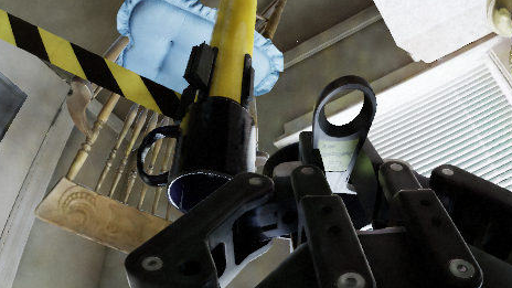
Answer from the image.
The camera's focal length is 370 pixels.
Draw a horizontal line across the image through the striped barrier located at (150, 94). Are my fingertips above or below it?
below
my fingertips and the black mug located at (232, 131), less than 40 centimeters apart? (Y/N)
Y
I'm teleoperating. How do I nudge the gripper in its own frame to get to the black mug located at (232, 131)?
5.9 centimeters to the left, then 5.8 centimeters down, then 16.2 centimeters forward
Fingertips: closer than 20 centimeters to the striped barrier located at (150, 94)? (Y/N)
N
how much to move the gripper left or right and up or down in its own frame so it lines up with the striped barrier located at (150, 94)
16.7 centimeters to the left, then 5.1 centimeters down
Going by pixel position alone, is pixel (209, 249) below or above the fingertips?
below
